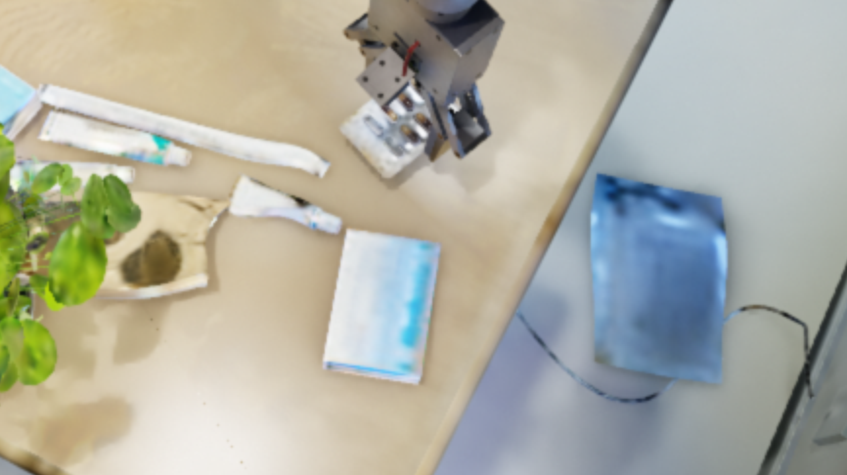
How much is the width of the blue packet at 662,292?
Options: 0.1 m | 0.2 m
0.2 m
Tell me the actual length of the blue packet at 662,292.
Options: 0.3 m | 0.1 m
0.3 m
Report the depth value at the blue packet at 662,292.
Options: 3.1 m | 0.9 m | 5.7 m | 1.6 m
1.6 m
